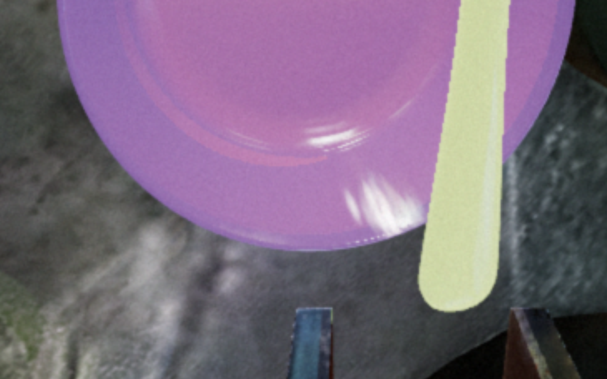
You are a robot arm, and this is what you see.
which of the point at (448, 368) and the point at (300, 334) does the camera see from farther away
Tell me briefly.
The point at (448, 368) is the farther one.
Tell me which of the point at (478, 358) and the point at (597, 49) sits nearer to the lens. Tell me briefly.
Looks like the point at (597, 49).
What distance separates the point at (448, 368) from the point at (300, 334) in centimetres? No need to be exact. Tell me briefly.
18 cm
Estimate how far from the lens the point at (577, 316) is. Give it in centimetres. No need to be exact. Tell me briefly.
The depth is 28 cm.
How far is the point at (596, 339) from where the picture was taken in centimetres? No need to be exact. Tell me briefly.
28 cm.
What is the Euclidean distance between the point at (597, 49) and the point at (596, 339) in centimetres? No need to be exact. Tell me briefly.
Close to 14 cm.
